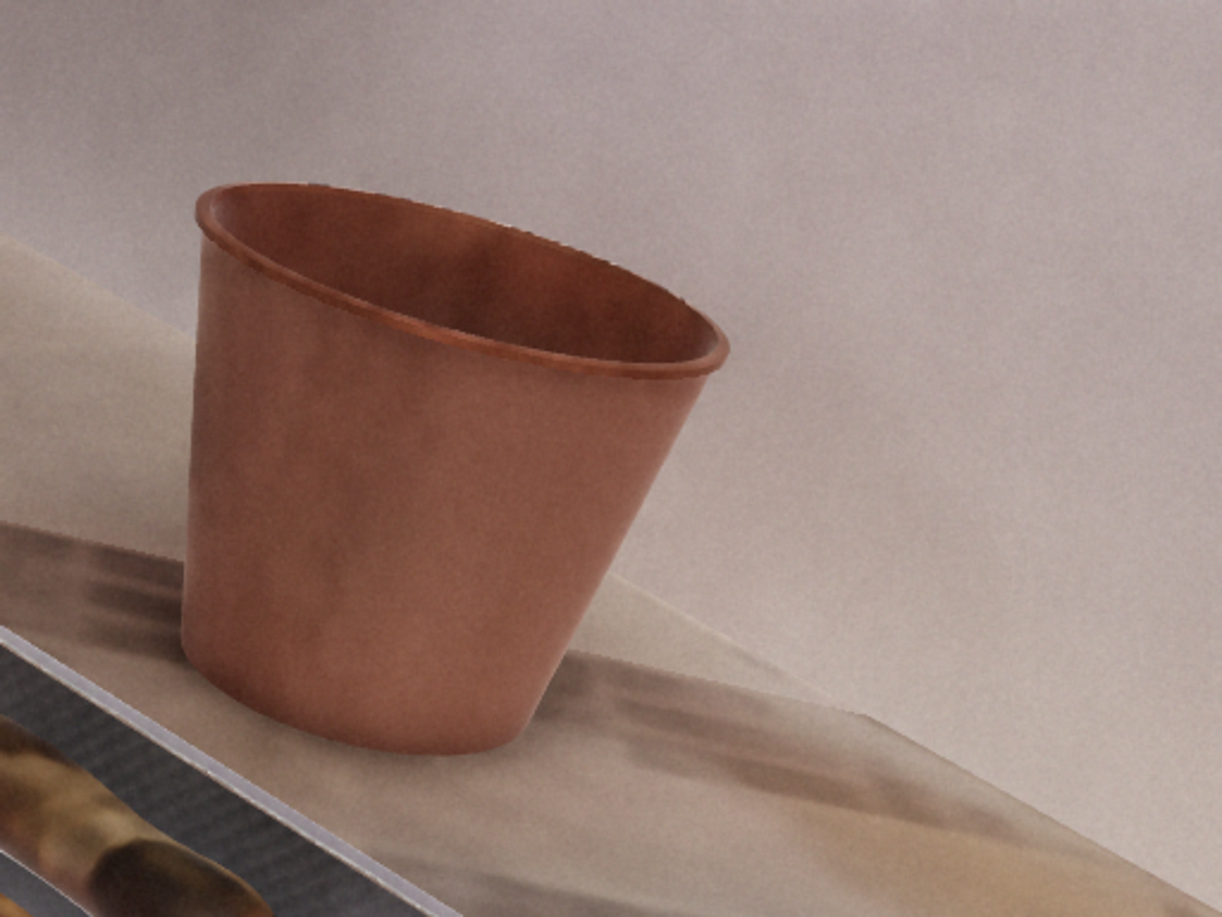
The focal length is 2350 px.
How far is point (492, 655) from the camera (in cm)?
52.2
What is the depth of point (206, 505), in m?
0.53
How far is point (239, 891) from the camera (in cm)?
40.6
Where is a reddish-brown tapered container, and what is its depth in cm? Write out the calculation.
Position in the image: (495, 414)
Edges: (191, 424), (627, 533)
Span in pixels = sqrt((627 - 191)**2 + (533 - 424)**2) = 449 px
Real span ~ 10.0 cm
Distance from the camera = focal length * real span / span in pixels = 2350 * 10.0 / 449 = 52.3 cm
